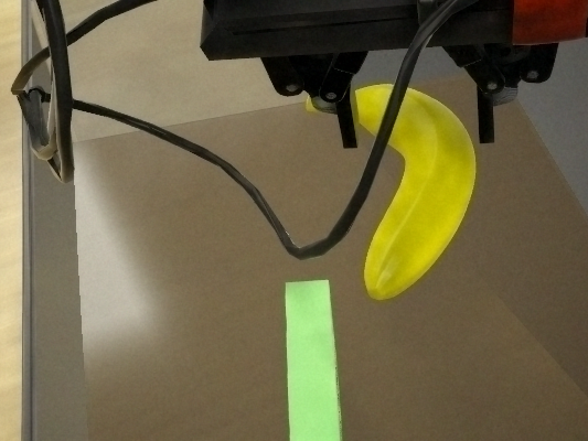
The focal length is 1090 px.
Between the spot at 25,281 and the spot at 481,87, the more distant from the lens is the spot at 481,87.
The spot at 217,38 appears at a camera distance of 37 cm.
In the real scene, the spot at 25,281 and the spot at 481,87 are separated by 22 cm, point to point.
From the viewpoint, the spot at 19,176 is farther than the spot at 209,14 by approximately 27 cm.
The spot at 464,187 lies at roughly 57 cm from the camera.
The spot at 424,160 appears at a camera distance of 58 cm.
